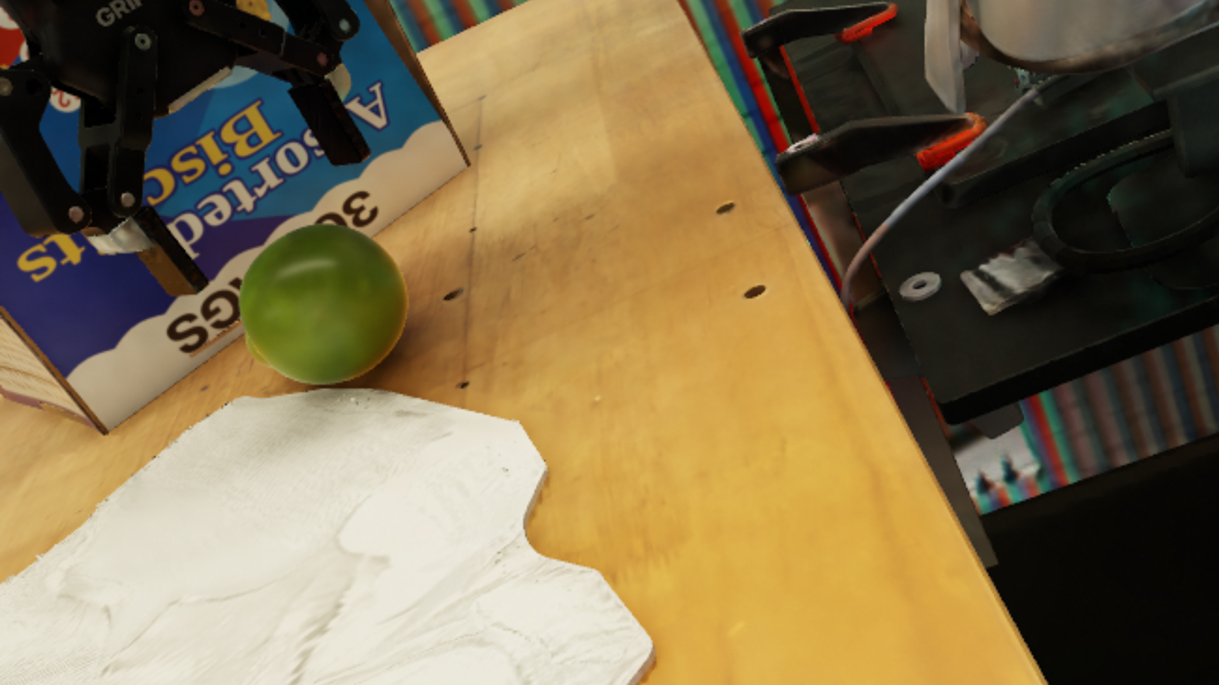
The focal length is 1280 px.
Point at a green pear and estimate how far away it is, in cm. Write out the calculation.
Position in the image: (293, 303)
Opposite edges: (242, 320), (406, 287)
Span in pixels = sqrt((406 - 242)**2 + (320 - 287)**2) = 167 px
Actual span ~ 6.5 cm
Distance = focal length * actual span / span in pixels = 1280 * 6.5 / 167 = 49.8 cm
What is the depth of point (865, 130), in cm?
64.9
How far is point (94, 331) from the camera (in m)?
0.594
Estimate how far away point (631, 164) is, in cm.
62.2
